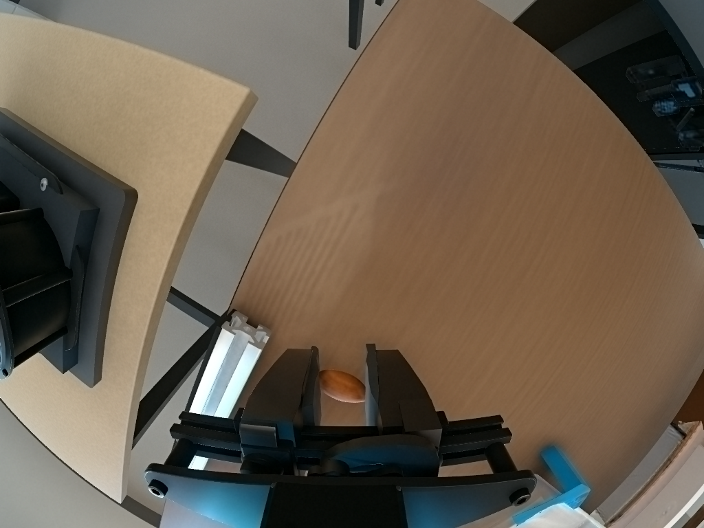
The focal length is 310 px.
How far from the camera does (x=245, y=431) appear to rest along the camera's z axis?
0.223ft

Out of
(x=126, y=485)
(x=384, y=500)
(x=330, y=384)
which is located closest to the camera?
(x=384, y=500)

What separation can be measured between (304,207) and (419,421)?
95 millimetres

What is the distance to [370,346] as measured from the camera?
0.374ft

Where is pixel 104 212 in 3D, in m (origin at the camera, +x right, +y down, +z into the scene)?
(-0.153, -0.032, 0.149)

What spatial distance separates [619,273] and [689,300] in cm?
11.9

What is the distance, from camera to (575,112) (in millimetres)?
121

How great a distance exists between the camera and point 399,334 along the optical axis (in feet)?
0.472

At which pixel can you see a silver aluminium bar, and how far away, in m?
(227,344), 0.122 m

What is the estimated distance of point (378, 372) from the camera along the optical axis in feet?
0.313

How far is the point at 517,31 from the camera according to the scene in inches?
4.40

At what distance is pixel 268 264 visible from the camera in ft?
0.445

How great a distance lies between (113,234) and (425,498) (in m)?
0.203

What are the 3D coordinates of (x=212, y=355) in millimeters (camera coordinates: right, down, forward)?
(-61, 40, 123)

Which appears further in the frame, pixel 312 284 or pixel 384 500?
pixel 312 284

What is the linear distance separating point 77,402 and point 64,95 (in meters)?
0.273

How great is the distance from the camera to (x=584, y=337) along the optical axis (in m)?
0.148

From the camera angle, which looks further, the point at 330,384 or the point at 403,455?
the point at 330,384
